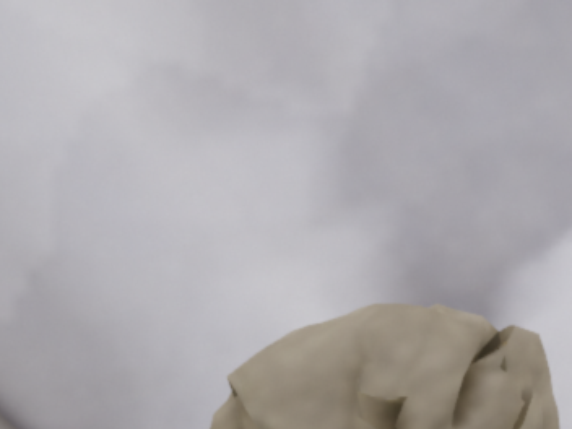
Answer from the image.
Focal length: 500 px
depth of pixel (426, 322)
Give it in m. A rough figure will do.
0.08 metres or so.
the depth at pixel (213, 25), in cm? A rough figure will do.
Estimated at 16 centimetres.
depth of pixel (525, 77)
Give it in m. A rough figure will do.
I'd estimate 0.13 metres.
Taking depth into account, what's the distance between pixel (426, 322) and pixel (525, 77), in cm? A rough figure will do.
Around 9 centimetres.
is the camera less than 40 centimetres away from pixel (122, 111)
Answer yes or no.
yes
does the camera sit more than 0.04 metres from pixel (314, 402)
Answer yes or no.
yes
